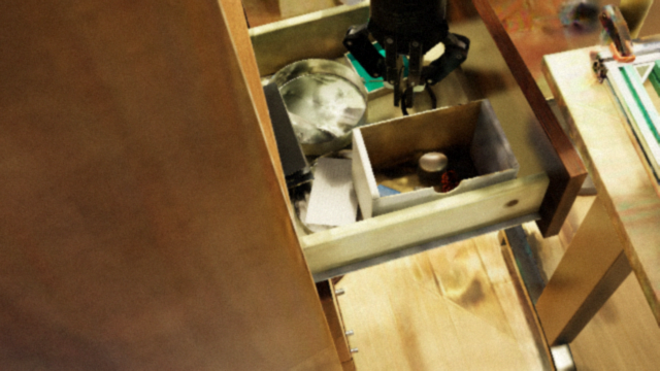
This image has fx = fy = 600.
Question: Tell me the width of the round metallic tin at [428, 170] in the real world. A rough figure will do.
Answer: Close to 3 cm.

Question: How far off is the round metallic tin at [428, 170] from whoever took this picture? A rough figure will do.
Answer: Approximately 64 cm.

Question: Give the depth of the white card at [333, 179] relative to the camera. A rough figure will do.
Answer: The camera is 67 cm from the white card at [333, 179].

